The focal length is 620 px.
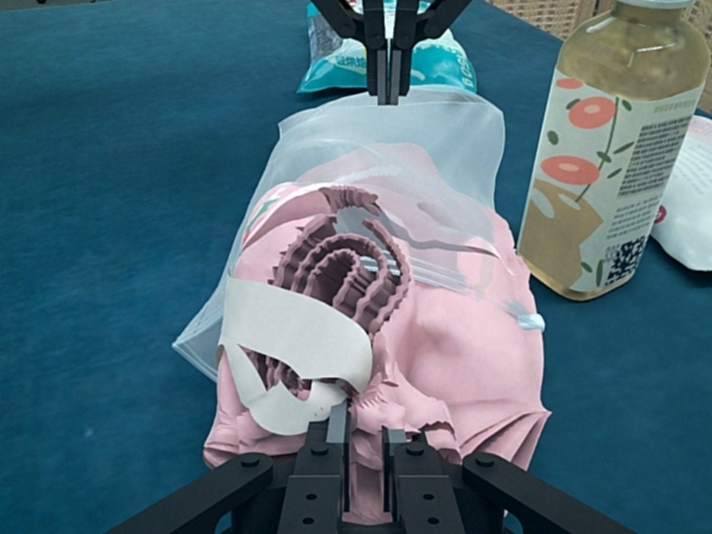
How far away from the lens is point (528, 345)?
24.5 centimetres

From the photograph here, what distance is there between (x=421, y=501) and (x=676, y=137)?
0.824 feet

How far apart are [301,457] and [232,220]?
0.27m

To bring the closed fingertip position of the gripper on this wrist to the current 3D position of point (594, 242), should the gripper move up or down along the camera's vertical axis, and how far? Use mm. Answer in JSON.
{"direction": "up", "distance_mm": 68}

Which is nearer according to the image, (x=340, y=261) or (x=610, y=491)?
(x=340, y=261)

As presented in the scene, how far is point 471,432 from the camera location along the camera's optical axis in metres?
0.22

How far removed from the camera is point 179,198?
0.44 metres

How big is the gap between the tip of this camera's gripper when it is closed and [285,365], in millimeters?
36

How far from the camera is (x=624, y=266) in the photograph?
0.35 metres

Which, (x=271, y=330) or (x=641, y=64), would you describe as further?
(x=641, y=64)

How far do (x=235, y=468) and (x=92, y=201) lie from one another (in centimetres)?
32.8

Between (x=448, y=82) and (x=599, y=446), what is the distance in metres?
0.37

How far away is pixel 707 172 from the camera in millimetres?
408

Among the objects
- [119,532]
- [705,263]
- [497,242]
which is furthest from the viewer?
[705,263]

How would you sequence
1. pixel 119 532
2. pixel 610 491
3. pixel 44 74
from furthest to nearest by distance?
1. pixel 44 74
2. pixel 610 491
3. pixel 119 532

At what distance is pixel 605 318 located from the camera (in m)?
0.34

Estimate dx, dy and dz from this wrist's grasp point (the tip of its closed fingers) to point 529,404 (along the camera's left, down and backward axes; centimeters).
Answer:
(-6.0, -0.5, -1.9)

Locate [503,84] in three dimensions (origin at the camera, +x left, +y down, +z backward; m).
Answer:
(-0.144, -0.179, -0.606)

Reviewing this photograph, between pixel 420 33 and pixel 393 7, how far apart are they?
345mm

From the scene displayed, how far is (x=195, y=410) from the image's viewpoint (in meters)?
0.29

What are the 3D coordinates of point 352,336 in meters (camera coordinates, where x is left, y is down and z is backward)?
(0.001, 0.022, -0.199)

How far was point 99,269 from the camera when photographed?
37.5 cm

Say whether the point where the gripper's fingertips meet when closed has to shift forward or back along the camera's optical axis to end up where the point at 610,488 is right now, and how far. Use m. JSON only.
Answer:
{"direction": "forward", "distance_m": 0.054}

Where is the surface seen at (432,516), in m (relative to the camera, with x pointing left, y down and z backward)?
(-0.016, 0.053, -0.132)

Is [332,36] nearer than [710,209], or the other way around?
[710,209]

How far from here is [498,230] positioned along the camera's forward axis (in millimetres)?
322

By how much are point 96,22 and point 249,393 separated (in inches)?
26.74
